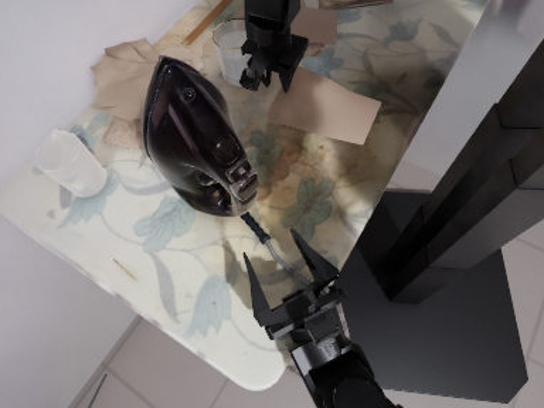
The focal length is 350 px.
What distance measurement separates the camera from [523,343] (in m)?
1.180

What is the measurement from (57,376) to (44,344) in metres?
0.186

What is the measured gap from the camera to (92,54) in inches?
26.63

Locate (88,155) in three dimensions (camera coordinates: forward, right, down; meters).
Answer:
(0.569, -0.307, -0.082)

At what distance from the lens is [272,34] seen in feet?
1.766

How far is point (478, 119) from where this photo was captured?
117.5 centimetres

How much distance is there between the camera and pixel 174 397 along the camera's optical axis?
3.849 feet

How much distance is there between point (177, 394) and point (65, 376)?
36.2 cm

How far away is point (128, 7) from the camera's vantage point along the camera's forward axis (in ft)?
2.289

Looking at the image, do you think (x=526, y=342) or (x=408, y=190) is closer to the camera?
(x=526, y=342)

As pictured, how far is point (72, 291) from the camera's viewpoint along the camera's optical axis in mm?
936

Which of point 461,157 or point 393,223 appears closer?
point 461,157

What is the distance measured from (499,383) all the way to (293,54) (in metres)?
0.971

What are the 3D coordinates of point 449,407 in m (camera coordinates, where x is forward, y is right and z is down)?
(1.112, 0.560, 0.642)

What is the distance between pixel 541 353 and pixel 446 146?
2.506 ft

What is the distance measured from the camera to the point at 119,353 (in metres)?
1.249

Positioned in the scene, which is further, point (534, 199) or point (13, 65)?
point (13, 65)

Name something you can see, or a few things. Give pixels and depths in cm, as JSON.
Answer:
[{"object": "long brown strip", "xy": [187, 40], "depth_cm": 78.6}, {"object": "black iron", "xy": [193, 123], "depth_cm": 36.1}, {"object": "translucent plastic cup", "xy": [65, 153], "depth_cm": 59.8}]
